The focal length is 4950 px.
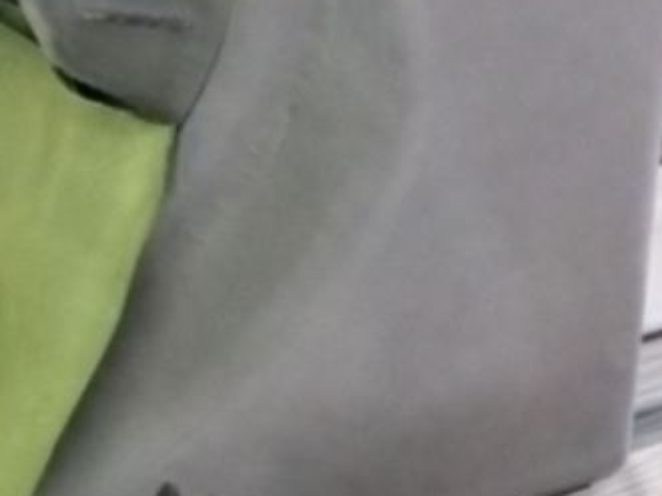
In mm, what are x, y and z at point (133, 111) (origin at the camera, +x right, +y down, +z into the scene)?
(-37, -25, 918)

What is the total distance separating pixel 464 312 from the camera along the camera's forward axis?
926mm

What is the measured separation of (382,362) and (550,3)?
0.111m

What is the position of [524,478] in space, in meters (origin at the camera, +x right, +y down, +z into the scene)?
(0.039, 0.046, 0.994)

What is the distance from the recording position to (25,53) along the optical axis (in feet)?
3.014

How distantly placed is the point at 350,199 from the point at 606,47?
0.056 m

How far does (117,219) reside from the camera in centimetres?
90.0

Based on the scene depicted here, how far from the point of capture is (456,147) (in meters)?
0.874

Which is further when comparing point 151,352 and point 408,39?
point 151,352

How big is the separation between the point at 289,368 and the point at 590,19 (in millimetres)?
105

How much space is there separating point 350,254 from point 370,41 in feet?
0.184

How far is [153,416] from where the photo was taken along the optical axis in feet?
3.045

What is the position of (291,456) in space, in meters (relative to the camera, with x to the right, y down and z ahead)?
(-0.008, 0.040, 0.951)

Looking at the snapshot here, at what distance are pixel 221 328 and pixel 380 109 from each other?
0.242ft

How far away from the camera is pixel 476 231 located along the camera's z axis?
2.960 feet

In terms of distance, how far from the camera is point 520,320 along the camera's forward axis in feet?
3.073

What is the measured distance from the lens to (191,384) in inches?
36.34

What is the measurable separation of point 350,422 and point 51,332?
7.3 centimetres

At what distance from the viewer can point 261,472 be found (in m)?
0.952
